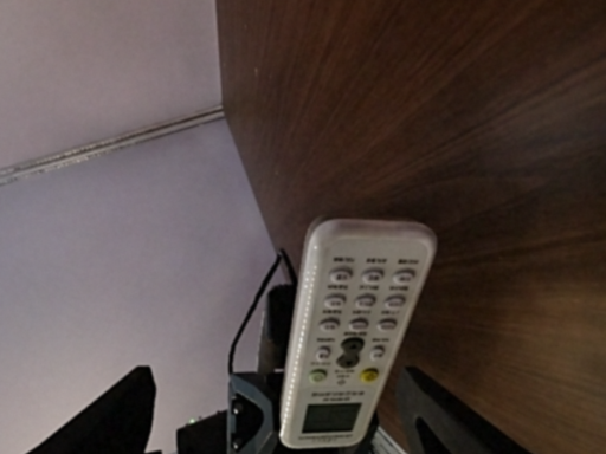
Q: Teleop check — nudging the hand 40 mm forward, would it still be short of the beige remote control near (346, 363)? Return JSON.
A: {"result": false}
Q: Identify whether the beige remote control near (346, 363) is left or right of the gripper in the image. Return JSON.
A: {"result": "right"}
